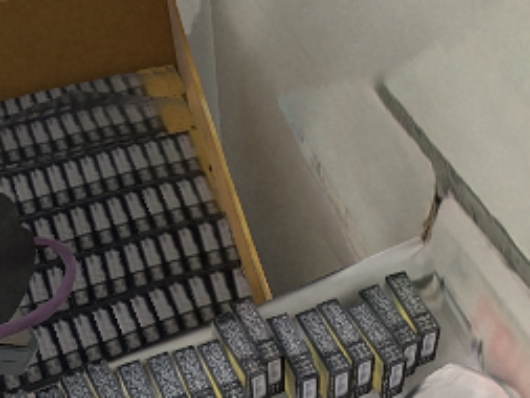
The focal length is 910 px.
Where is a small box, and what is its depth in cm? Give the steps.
Position in the image: (348, 344)
Edge pixels: (332, 299), (368, 392)
Apparent span = sqrt((368 - 332)**2 + (392 - 299)**2) = 100 px
Actual span ~ 7.9 cm
Distance = focal length * actual span / apparent span = 910 * 7.9 / 100 = 71.9 cm
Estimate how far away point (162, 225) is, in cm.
96.4
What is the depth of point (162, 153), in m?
1.028
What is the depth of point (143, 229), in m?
0.960
